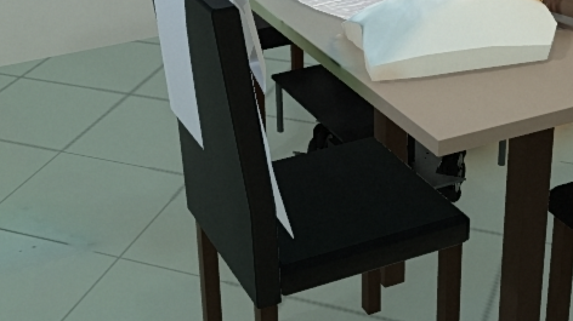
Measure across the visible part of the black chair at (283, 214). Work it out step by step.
Real size: about 51.2 cm
Endpoints: (195, 226), (442, 195)
Apparent size = sqrt((442 - 195)^2 + (226 - 195)^2) = 249 px
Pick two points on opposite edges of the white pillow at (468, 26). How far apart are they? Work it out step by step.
Real size: about 38.7 cm
Endpoints: (353, 42), (552, 15)
Apparent size = sqrt((552 - 353)^2 + (42 - 15)^2) = 201 px
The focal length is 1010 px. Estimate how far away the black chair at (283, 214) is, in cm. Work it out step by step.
Distance = focal length * real size / apparent size = 1010 * 51.2 / 249 = 207.7 cm
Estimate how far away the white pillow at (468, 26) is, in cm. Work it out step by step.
Distance = focal length * real size / apparent size = 1010 * 38.7 / 201 = 194.5 cm
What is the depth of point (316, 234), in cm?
194.7
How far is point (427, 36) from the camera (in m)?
1.852
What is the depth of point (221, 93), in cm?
171.2
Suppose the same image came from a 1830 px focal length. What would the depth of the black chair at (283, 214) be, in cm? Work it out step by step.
Distance = focal length * real size / apparent size = 1830 * 51.2 / 249 = 376.3 cm
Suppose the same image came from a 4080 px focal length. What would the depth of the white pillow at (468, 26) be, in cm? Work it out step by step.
Distance = focal length * real size / apparent size = 4080 * 38.7 / 201 = 785.6 cm
